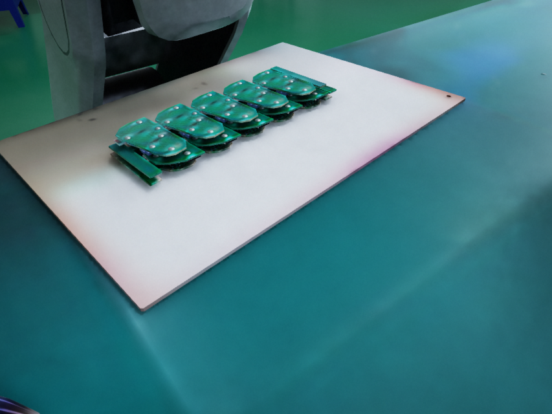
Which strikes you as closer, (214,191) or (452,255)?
(452,255)

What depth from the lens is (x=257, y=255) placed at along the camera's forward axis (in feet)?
0.484

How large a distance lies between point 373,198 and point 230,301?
0.074 meters

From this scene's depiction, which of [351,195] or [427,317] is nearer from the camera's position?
[427,317]

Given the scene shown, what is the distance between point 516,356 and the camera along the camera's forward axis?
0.118 metres

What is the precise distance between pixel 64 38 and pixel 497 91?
0.439 m

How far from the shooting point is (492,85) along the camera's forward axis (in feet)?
0.842

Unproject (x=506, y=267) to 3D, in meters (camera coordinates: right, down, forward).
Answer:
(0.075, 0.020, 0.144)

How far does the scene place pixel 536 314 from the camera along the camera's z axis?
129mm

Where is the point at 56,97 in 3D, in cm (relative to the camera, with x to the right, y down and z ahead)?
(-34.5, -17.2, 65.8)

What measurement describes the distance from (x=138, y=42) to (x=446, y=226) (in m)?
0.676

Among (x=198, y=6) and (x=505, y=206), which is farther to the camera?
(x=198, y=6)

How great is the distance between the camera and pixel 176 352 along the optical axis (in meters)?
0.118

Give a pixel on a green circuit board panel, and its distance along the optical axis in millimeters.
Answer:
(165, 140), 185 millimeters

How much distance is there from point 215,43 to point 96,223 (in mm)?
528

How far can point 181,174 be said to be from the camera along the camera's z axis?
0.182 metres

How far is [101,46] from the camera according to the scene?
459 mm

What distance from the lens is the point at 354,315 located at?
12.8cm
